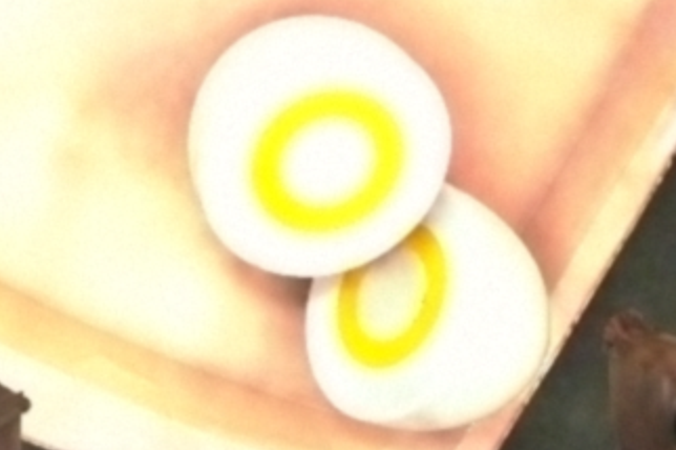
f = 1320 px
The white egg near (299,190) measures 0.039 m across.
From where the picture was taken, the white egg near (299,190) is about 0.194 m away.
